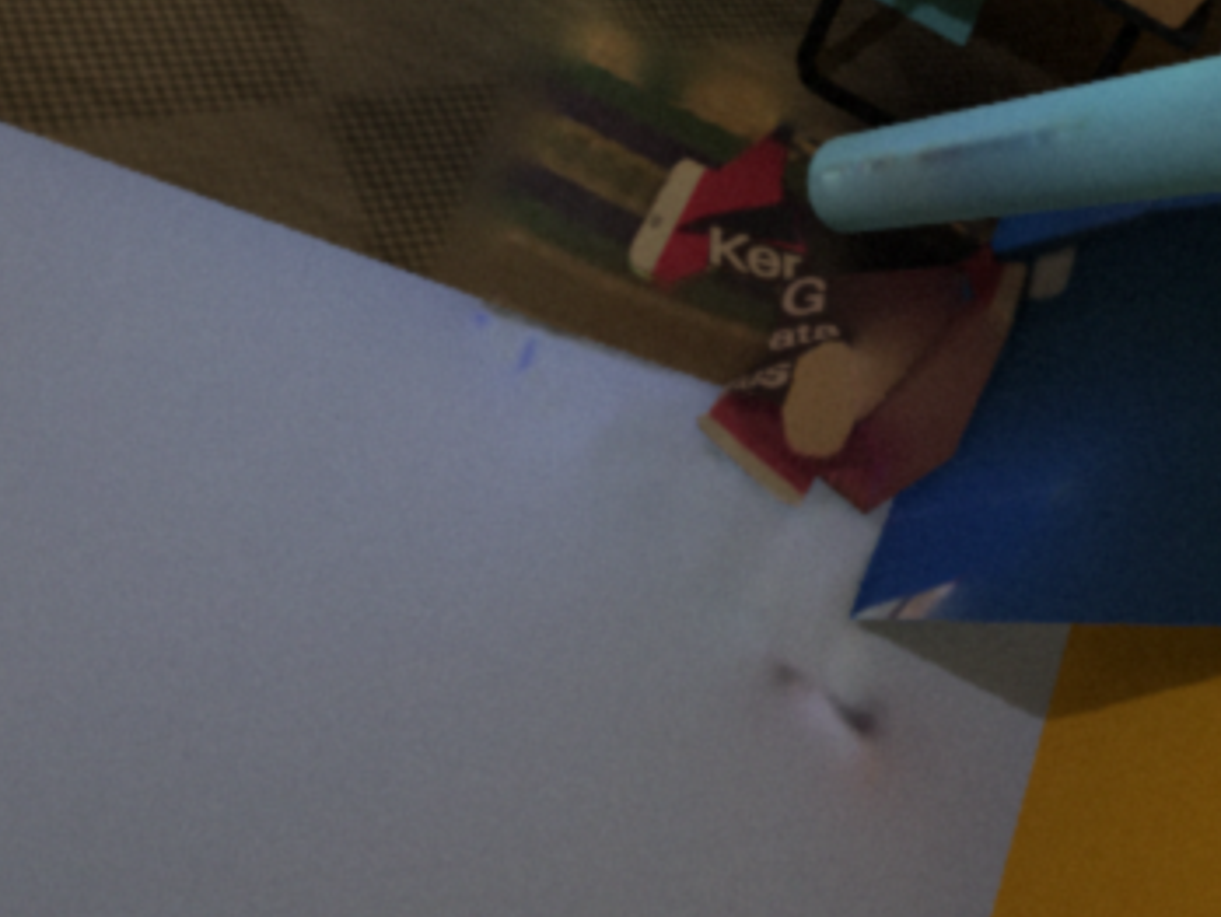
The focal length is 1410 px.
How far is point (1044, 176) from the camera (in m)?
1.150
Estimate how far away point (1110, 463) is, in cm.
110.6
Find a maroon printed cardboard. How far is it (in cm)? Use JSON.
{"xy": [893, 351], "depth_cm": 132.1}
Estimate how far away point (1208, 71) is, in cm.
103.5
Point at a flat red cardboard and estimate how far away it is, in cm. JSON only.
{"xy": [697, 229], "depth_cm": 135.0}
